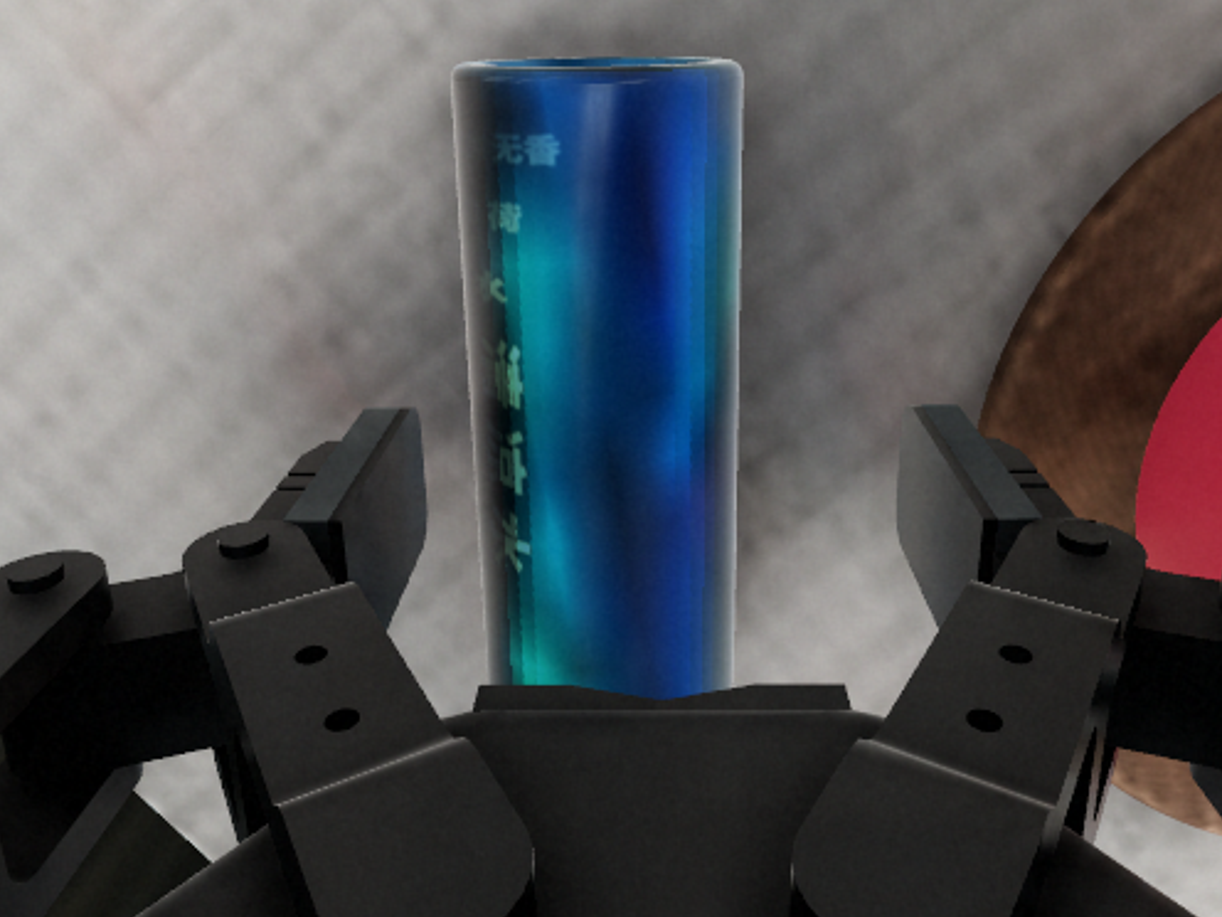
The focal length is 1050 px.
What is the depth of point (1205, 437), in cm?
15.9
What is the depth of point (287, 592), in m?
0.099
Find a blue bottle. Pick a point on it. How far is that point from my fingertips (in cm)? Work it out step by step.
Where the fingertips would meet: pixel (660, 465), depth ~ 15.4 cm
Blue bottle: pixel (580, 181), depth ~ 12.8 cm
Forward = object depth - fingertip depth = 12.8 - 15.4 = -2.6 cm
Right of the fingertips ~ -1.0 cm
Down from the fingertips ~ -3.8 cm
Straight-line distance = sqrt(forward**2 + right**2 + down**2) = sqrt((-2.6)**2 + (-1.0)**2 + (-3.8)**2) = 4.7 cm
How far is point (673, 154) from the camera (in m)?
0.130
